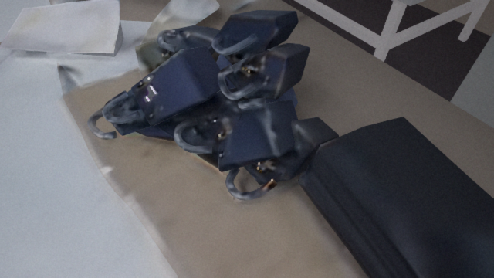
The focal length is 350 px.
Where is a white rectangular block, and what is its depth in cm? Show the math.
Location: (79, 24)
Endpoints: (10, 28), (121, 28)
Size in pixels = 121 − 10 = 111 px
Physical size ≈ 39.0 cm
Depth = focal length × physical size / size in pixels = 350 × 39.0 / 111 = 123.0 cm
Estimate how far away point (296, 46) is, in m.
0.98
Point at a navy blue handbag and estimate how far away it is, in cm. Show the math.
Location: (196, 67)
Endpoints: (139, 104), (216, 63)
Size in pixels = √((216 − 139)² + (104 − 63)²) = 87 px
Physical size ≈ 24.5 cm
Depth = focal length × physical size / size in pixels = 350 × 24.5 / 87 = 98.6 cm
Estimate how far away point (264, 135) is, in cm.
87.9
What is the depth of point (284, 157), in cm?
89.5
